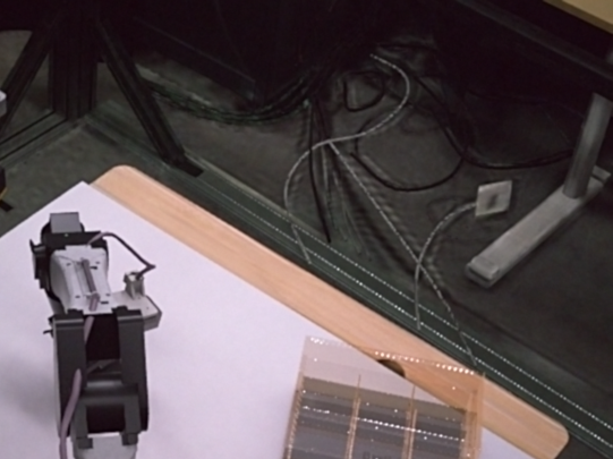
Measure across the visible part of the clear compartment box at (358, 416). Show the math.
Physical size ≈ 23.0 cm
Edges: (291, 403), (481, 442)
Size in the image = √((481 - 291)² + (442 - 403)²) = 194 px
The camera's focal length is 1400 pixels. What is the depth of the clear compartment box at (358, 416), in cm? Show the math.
Depth = focal length · physical size / size in the image = 1400 · 23.0 / 194 = 166.0 cm
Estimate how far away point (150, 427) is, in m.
1.779
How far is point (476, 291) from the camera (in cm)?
293.7
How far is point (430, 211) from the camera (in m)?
3.124
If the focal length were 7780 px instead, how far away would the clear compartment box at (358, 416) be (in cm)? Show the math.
Depth = focal length · physical size / size in the image = 7780 · 23.0 / 194 = 922.4 cm
